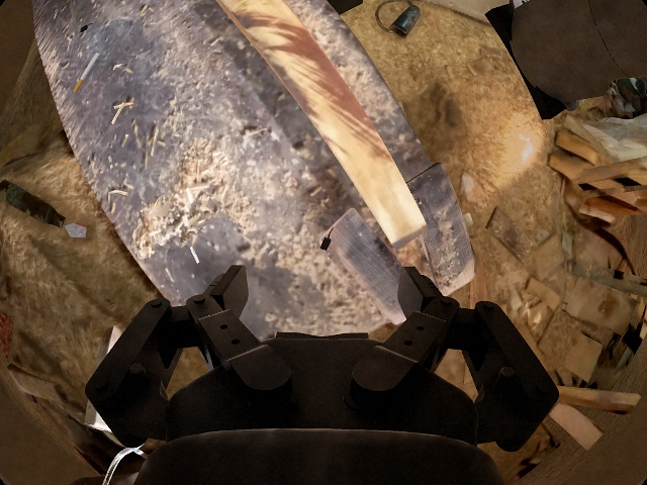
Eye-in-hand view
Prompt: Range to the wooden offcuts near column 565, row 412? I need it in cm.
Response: 57.3cm

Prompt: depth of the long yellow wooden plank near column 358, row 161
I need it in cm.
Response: 23.6cm

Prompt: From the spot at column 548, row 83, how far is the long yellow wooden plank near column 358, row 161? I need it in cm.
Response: 29.4cm

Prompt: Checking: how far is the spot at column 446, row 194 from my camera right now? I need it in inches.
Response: 12.2in

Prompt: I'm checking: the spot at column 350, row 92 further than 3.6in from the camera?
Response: yes

